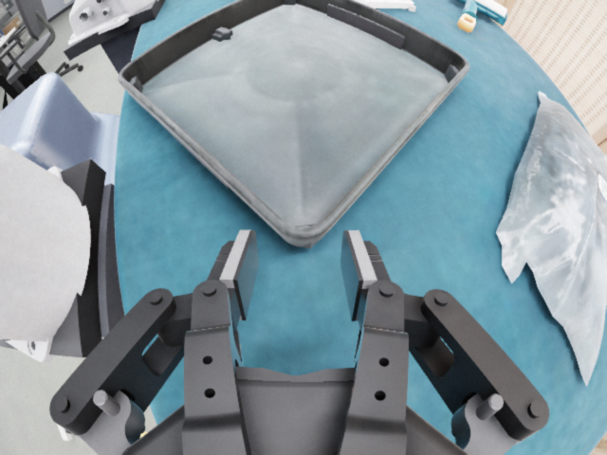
Checking: how far is point column 594, row 273 from my camera right now, in millimetres? Digits only.

134

Taking 510 mm as the threshold, is the black tray @ column 289, row 110 beyond it from the camera? Answer yes or no.

no

Estimate the distance that separates the black tray @ column 289, row 110 and the translucent plastic bag @ column 573, row 245. (Unit: millimetres) Digits only.

288

depth from camera for point column 335, row 179
(Unit: millimetres) Digits only.

197

How far away from the viewer does the translucent plastic bag @ column 573, row 245 sit, in millimetres? Digits only.

145

What's the depth to point column 64, row 309, in millimetres? Digits only.

134

What's the range from the camera to point column 428, row 356, in millimetres? Digits only.

78

How far away does point column 436, row 313 sit from the point where this was shot, in millimetres? Digits only.

72

